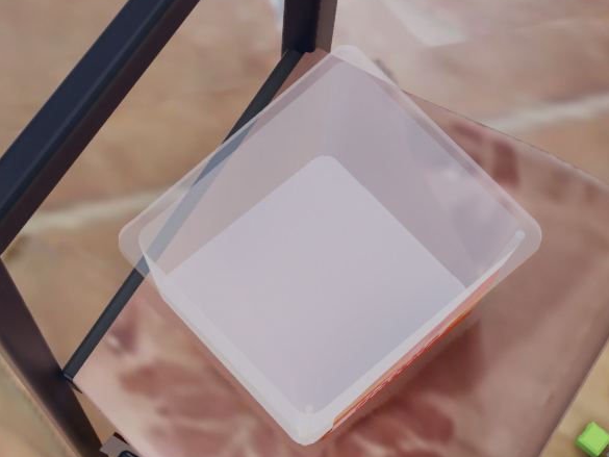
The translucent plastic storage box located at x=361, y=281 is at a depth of 2.8 feet.
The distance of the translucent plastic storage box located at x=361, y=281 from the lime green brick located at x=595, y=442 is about 0.6 feet.
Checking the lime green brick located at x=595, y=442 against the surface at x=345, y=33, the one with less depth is the lime green brick located at x=595, y=442.
